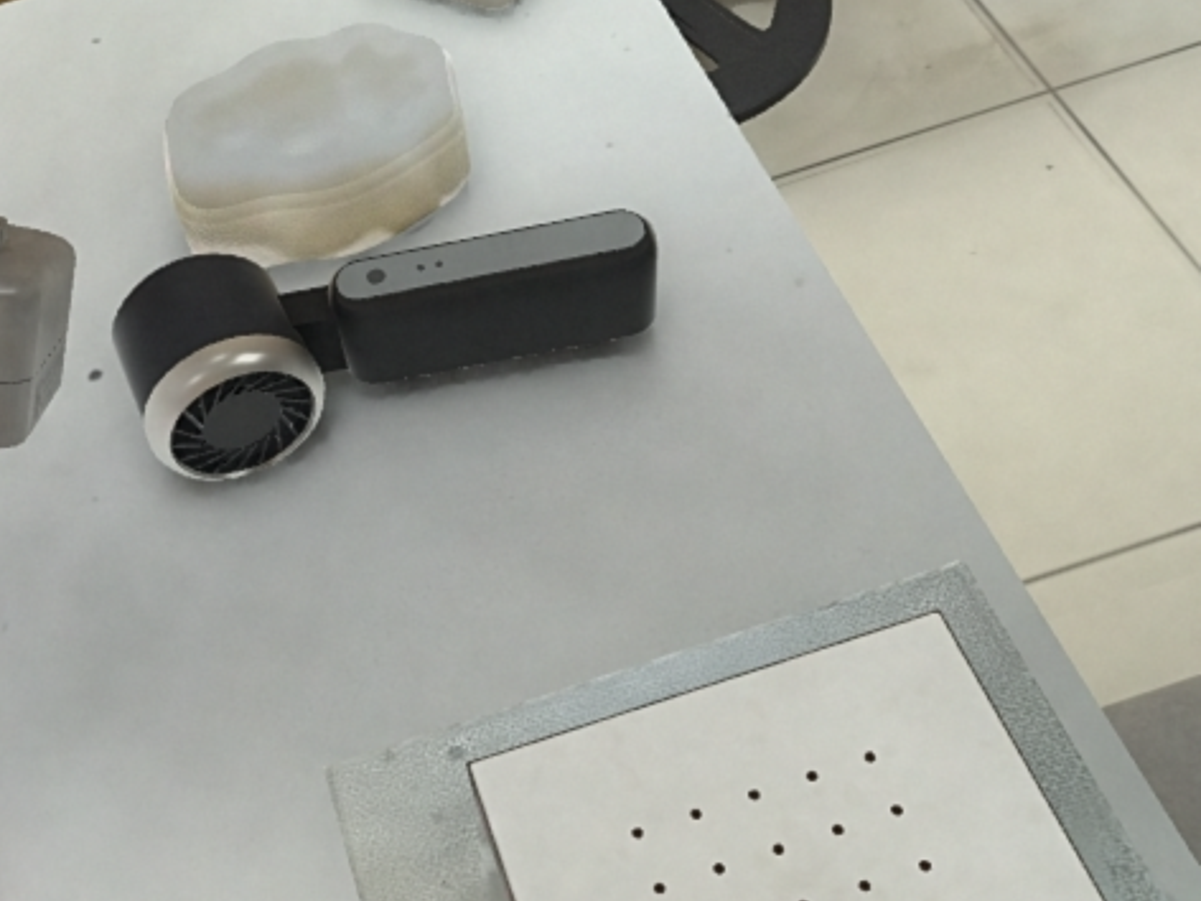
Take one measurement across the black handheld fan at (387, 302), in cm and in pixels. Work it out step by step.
Real span ≈ 16.5 cm
Edges: (132, 396), (635, 213)
Span in pixels = sqrt((635 - 132)^2 + (396 - 213)^2) = 535 px
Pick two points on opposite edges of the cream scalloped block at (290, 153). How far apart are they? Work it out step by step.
Real span ≈ 10.5 cm
Edges: (168, 182), (462, 113)
Span in pixels = sqrt((462 - 168)^2 + (182 - 113)^2) = 302 px
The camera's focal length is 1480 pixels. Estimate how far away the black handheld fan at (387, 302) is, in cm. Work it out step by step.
Depth = focal length * real span / span in pixels = 1480 * 16.5 / 535 = 45.6 cm
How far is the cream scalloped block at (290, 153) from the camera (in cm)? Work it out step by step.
Depth = focal length * real span / span in pixels = 1480 * 10.5 / 302 = 51.5 cm
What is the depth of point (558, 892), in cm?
24.6
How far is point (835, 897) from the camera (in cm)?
23.9
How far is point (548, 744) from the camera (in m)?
0.261
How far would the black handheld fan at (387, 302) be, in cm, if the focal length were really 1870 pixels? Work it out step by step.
Depth = focal length * real span / span in pixels = 1870 * 16.5 / 535 = 57.7 cm
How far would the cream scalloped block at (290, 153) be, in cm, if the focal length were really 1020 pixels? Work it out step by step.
Depth = focal length * real span / span in pixels = 1020 * 10.5 / 302 = 35.5 cm
